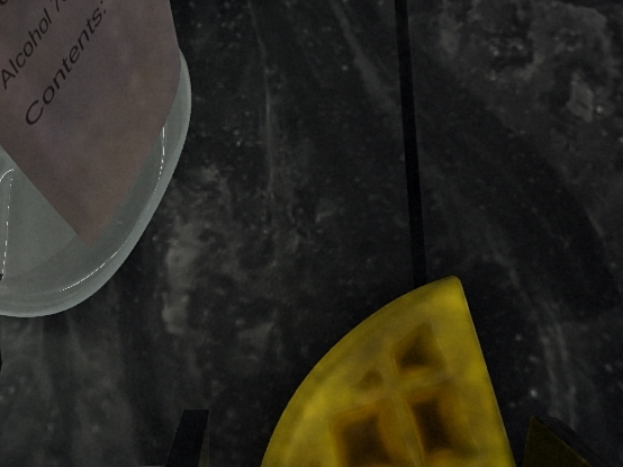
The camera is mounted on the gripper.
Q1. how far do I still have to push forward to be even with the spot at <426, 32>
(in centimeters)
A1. 8.6

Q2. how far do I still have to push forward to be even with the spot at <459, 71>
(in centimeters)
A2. 7.8

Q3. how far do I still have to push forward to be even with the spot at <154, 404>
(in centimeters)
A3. 2.2

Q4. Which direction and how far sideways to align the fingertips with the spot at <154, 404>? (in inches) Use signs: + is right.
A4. -2.5

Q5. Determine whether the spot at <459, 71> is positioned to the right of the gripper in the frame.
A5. Yes.

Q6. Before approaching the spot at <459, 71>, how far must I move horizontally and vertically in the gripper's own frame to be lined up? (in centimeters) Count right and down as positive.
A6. [+4.7, -10.6]

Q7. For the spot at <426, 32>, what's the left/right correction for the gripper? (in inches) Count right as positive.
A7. +1.4

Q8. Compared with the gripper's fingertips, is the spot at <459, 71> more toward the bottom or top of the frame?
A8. Top.

